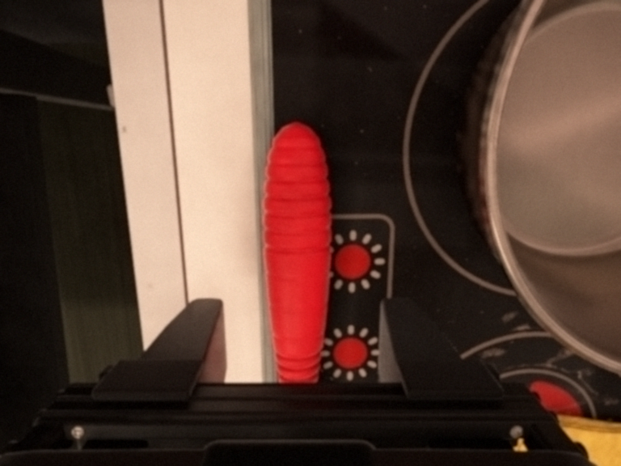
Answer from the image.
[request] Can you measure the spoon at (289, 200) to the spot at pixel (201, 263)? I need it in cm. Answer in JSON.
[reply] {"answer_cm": 4.8}
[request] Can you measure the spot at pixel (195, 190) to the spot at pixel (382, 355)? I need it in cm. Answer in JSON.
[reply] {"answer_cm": 8.3}
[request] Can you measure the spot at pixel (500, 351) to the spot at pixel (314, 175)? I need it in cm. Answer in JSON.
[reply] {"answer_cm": 10.1}
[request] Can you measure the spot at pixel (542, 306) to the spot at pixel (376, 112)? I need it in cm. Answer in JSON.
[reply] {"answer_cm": 7.5}
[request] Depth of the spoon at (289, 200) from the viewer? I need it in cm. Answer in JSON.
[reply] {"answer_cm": 11.7}
